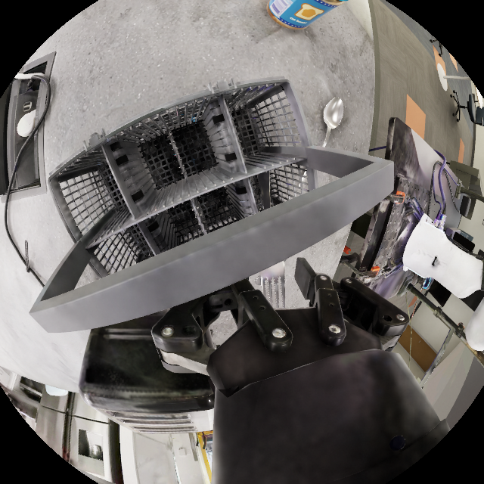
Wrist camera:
The off-center distance of the silver spoon from the gripper centerline is 13.2 centimetres to the right.
The side offset from the fingertips to the spot at (x=368, y=72) works out to 22.4 centimetres to the right.
Measured from the fingertips in the gripper frame, the black power cable at (x=27, y=268) lies 42.3 centimetres to the left, 3.4 centimetres down and 1.5 centimetres forward.
The spot at (x=29, y=187) sits 37.3 centimetres from the gripper's fingertips.
The arm brings its fingertips to the spot at (x=44, y=243) by translating the gripper 35.9 centimetres to the left, 0.9 centimetres up and 3.8 centimetres forward.
Along the gripper's pointing direction, the silver spoon lies ahead of the fingertips by 14.2 centimetres.
